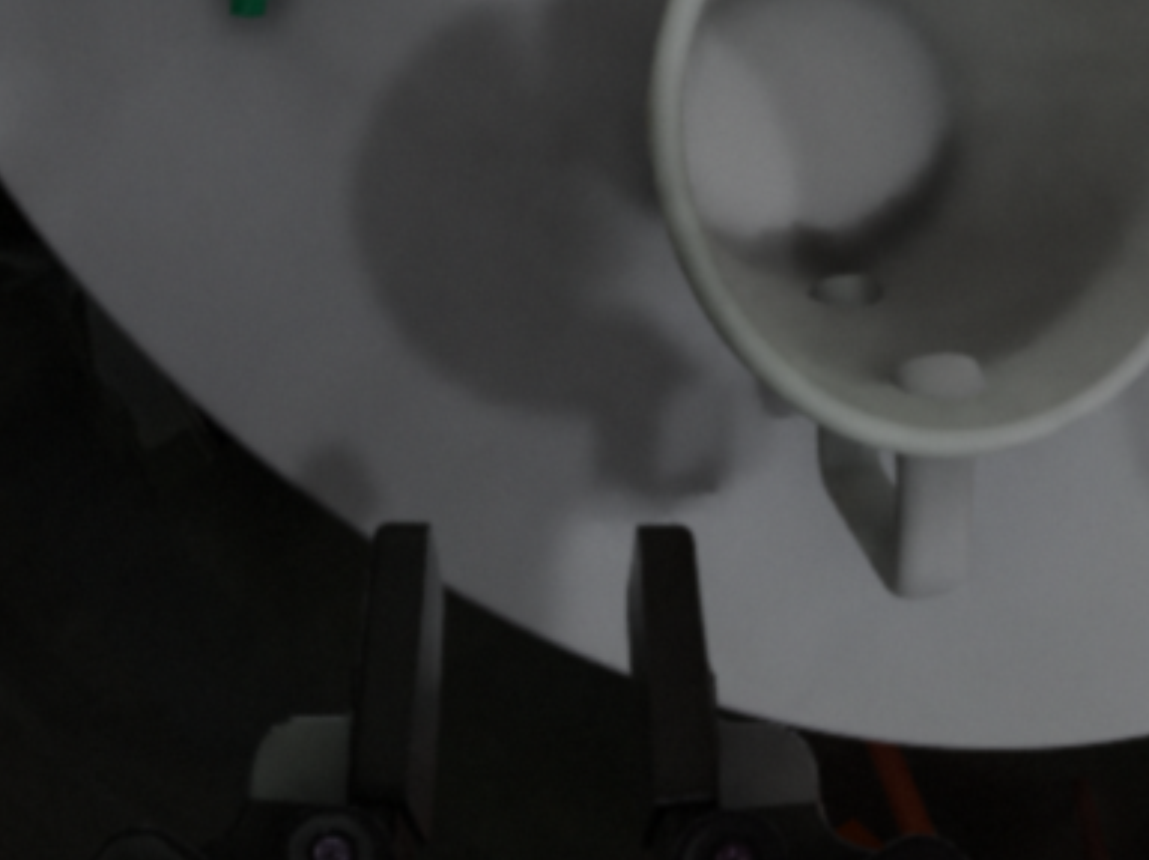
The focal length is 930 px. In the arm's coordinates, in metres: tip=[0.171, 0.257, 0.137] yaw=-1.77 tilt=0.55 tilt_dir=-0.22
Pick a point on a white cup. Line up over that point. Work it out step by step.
White cup: pixel (878, 177)
Spot straight below the gripper: (530, 374)
Gap right in the picture ~ 0.079 m
Gap up in the picture ~ 0.048 m
Picture right, in the arm's axes = (cos(yaw), sin(yaw)) = (cos(-1.77), sin(-1.77)) = (-0.198, -0.980)
Picture up, in the arm's axes = (-sin(yaw), cos(yaw)) = (0.980, -0.198)
Move = gap right * picture right + gap up * picture up = 0.079 * (-0.198, -0.980) + 0.048 * (0.980, -0.198) = (0.031, -0.087) m
Target = tip + move = (0.171, 0.257) + (0.031, -0.087) = (0.202, 0.170) m
Distance to move = sqrt(0.031**2 + (-0.087)**2) = 0.092 m
Lined up before moving (within 0.02 m)? 0.092 >= 0.02, so no
